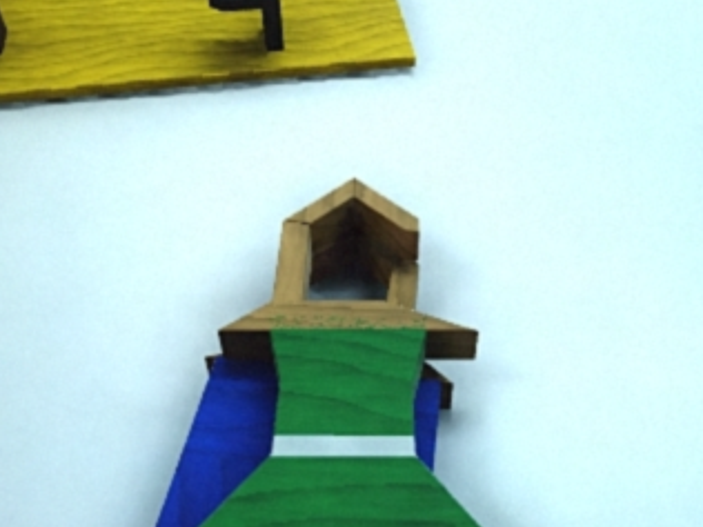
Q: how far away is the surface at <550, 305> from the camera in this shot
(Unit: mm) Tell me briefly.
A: 134mm, roughly.
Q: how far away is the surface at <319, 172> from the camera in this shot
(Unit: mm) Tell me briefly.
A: 161mm, roughly.
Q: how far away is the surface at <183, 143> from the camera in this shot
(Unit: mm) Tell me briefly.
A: 169mm, roughly.
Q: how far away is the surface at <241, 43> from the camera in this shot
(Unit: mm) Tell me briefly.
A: 190mm, roughly.
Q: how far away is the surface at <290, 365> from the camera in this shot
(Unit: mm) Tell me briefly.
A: 108mm, roughly.
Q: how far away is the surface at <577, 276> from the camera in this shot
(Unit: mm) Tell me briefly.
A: 139mm, roughly.
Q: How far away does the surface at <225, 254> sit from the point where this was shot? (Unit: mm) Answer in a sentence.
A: It's roughly 145mm from the lens.
